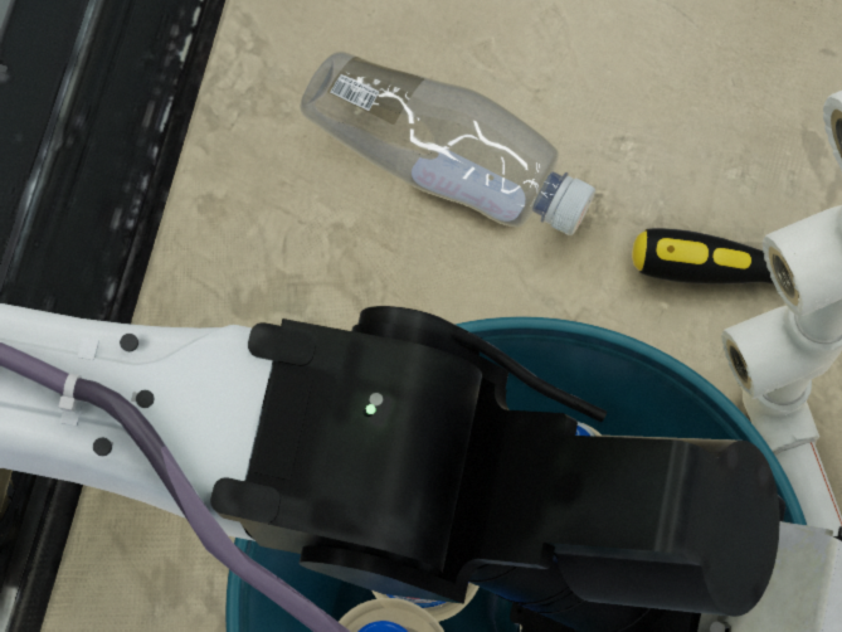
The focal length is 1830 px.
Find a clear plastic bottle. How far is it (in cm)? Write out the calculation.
Pixel: (500, 151)
Opposite edges: (314, 73), (562, 197)
Span in the image = √((562 - 314)² + (197 - 73)²) = 277 px
Physical span ≈ 16.3 cm
Distance = focal length · physical span / span in the image = 1830 · 16.3 / 277 = 107.7 cm
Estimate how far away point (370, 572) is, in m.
0.567
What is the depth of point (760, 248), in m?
1.088
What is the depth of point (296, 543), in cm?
58.7
